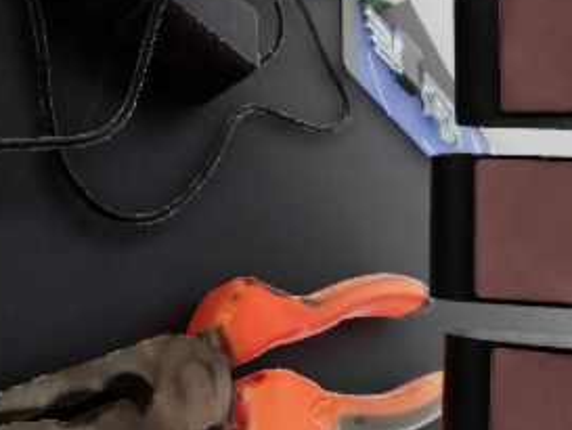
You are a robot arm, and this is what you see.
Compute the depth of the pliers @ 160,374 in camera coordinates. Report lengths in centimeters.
around 18.0 cm

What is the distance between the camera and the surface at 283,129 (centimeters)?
around 31.2 cm

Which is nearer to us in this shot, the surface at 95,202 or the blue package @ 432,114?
the surface at 95,202

